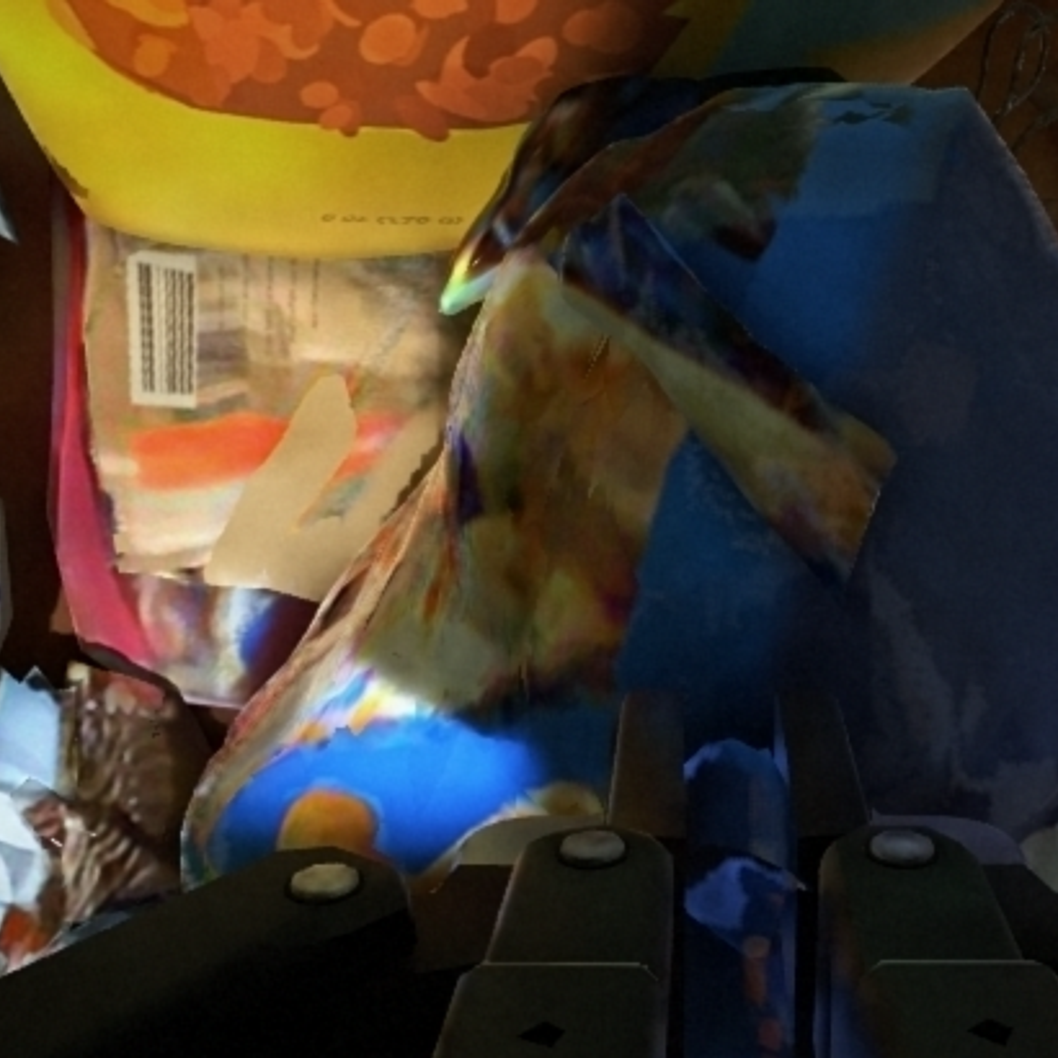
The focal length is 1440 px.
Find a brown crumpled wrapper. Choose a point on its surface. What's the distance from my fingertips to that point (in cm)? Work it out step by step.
Where the fingertips would meet: pixel (730, 781), depth ≈ 15.3 cm
Brown crumpled wrapper: pixel (158, 736), depth ≈ 26.7 cm
Forward = object depth - fingertip depth = 26.7 - 15.3 = 11.4 cm
Right of the fingertips ≈ -10.3 cm
Down from the fingertips ≈ 0.5 cm
Distance = sqrt(forward^2 + right^2 + down^2) = sqrt(11.4^2 + (-10.3)^2 + 0.5^2) = 15.4 cm
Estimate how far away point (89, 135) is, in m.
0.214
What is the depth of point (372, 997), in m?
0.099
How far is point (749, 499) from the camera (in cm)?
15.7
